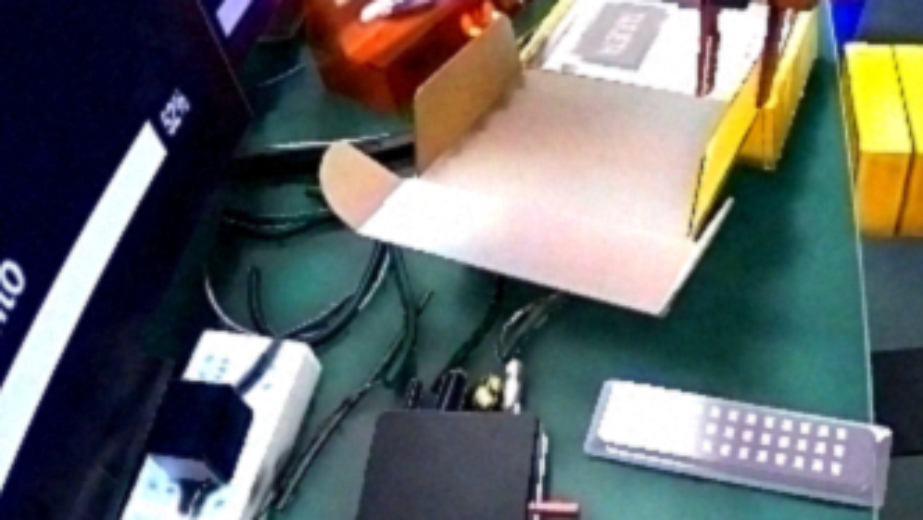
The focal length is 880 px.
How much does the grey remote control measure along its longest side? Use a full sentence.
The real-world length of the grey remote control comes to approximately 18.5cm.
Where along the depth axis is the black set-top box at 443,490, counting from the camera? Use a full sentence.
The z-distance from the camera to the black set-top box at 443,490 is 51.8cm.
Can you estimate how wide the grey remote control actually is? Use a full sentence.
To grasp the grey remote control, the gripper must open about 5.1cm.
